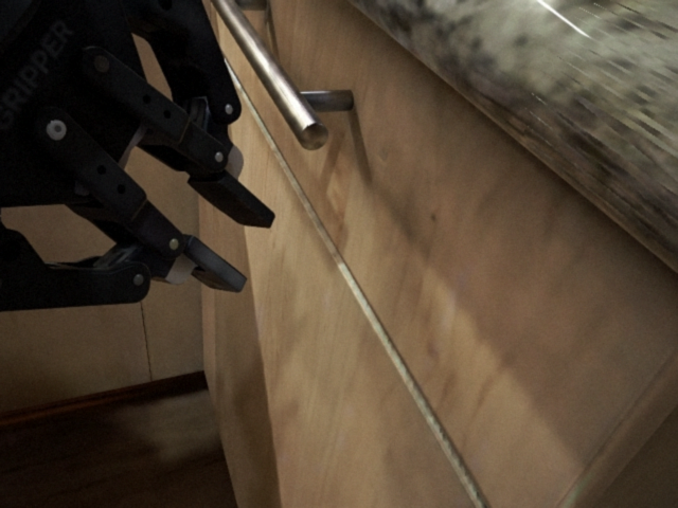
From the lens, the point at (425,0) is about 12.2cm away.
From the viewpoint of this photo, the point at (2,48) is 13.6cm away.
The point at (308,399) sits 36.4cm from the camera.
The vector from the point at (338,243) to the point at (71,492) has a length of 80.1cm.
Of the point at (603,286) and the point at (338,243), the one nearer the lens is the point at (603,286).
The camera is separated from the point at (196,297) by 82.2cm.
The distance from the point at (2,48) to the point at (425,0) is 10.1cm.
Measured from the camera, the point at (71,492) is 85.9cm away.
